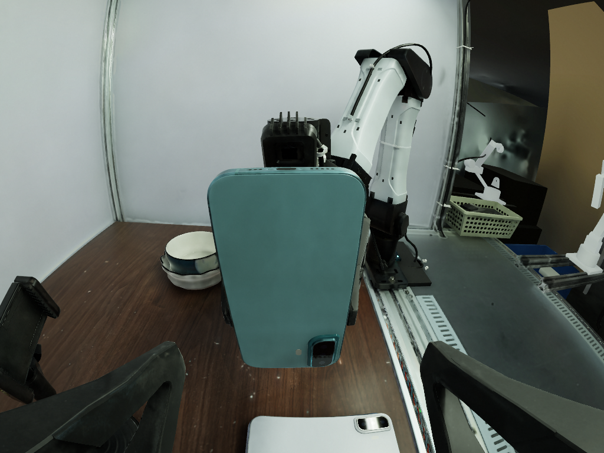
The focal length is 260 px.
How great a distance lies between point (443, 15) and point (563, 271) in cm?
102.6

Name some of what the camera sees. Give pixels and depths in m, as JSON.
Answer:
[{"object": "pale green basket", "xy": [511, 214], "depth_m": 0.730}, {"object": "phone", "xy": [273, 288], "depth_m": 0.137}, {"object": "white scalloped bowl", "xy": [188, 284], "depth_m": 0.426}]

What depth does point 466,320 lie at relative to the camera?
1.277ft

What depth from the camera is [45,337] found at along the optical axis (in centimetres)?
25.9

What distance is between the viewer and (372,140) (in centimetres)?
34.5

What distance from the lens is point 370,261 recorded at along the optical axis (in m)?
0.539

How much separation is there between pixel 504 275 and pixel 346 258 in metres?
0.634

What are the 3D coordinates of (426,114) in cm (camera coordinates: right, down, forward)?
(34.5, -31.1, 63.0)

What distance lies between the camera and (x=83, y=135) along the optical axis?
52.2cm

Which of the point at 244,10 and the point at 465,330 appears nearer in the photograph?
the point at 465,330

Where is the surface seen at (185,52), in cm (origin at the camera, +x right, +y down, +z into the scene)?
(-31.2, -46.6, 55.3)

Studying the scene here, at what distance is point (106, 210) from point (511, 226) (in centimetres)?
135.4

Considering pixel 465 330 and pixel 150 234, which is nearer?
pixel 465 330

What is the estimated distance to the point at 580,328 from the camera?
1.031ft

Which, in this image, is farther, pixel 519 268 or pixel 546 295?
pixel 519 268

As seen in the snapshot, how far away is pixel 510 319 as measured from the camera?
1.242 ft

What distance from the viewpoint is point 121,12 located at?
1.541ft

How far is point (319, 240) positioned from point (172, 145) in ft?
2.283
